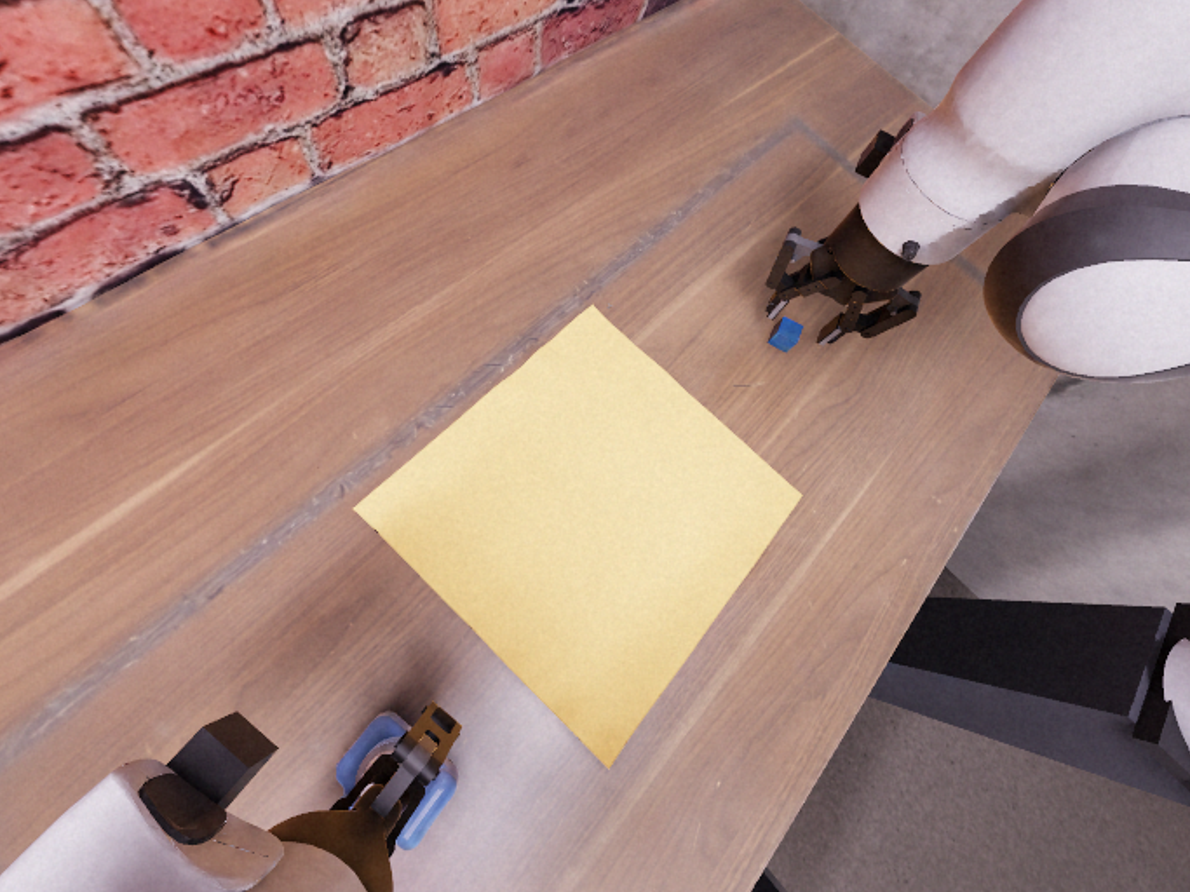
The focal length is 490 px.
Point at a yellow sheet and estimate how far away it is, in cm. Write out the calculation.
Pixel: (617, 558)
Endpoints: (478, 400), (705, 632)
Size in pixels = sqrt((705 - 478)^2 + (632 - 400)^2) = 325 px
Actual size: about 30.1 cm
Distance from the camera = focal length * actual size / size in pixels = 490 * 30.1 / 325 = 45.4 cm
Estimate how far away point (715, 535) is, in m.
0.471
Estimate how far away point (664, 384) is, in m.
0.515
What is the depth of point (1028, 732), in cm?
64.8
